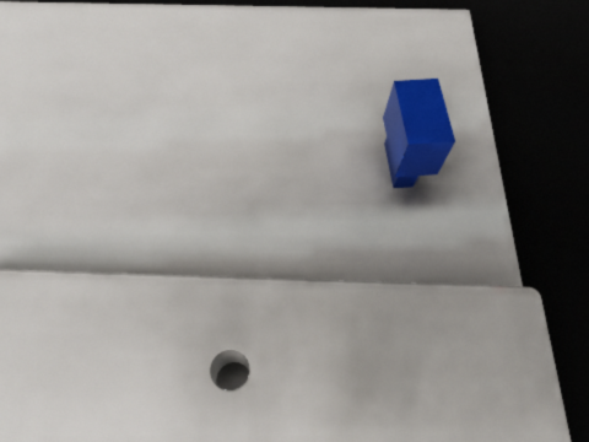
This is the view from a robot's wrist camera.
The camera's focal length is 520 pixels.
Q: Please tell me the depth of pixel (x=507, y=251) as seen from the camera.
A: ~150 millimeters
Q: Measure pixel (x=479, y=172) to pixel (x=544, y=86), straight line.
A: ~51 millimeters
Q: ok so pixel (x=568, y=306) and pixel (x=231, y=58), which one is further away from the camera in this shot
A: pixel (x=231, y=58)
